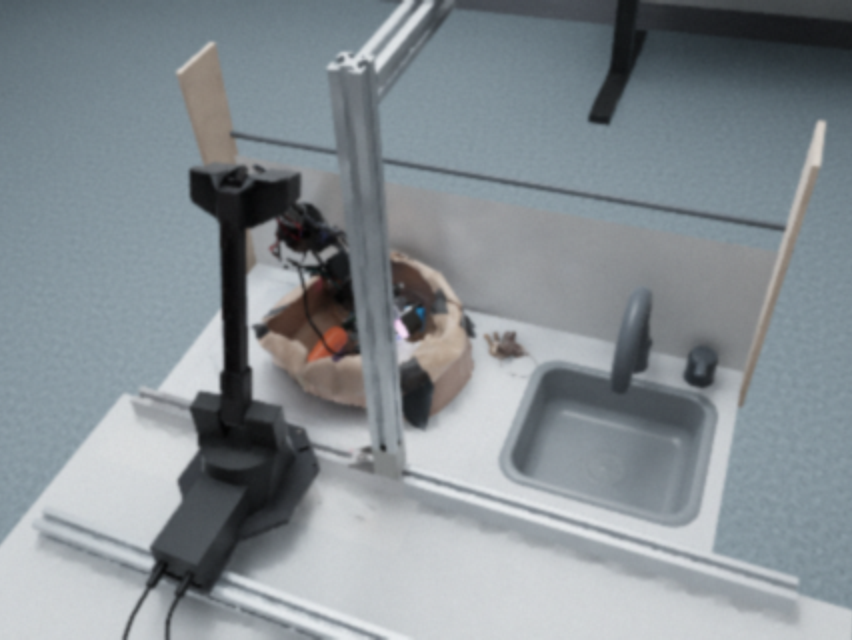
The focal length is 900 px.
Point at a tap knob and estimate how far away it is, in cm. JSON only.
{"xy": [705, 361], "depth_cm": 111.6}
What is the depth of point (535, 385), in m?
1.167
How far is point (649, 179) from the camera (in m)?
2.742
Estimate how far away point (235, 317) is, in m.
0.938
